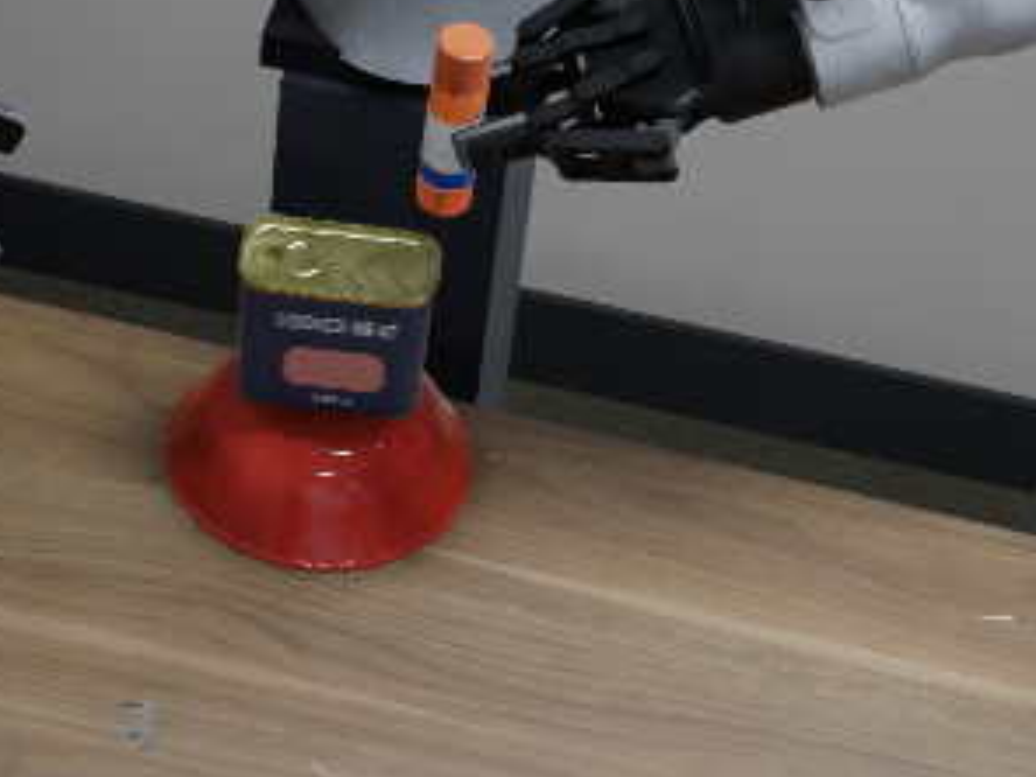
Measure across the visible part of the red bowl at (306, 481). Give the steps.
True span ≈ 16.2 cm
Edges: (165, 449), (472, 483)
Span in the image = √((472 − 165)² + (483 − 449)²) = 309 px
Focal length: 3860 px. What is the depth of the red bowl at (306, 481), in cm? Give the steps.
Distance = focal length × true span / span in the image = 3860 × 16.2 / 309 = 202.4 cm
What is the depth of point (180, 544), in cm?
199.3
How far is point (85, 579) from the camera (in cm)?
196.9
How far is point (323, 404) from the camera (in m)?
1.988
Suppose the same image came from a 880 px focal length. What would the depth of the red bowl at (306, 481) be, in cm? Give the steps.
Distance = focal length × true span / span in the image = 880 × 16.2 / 309 = 46.1 cm
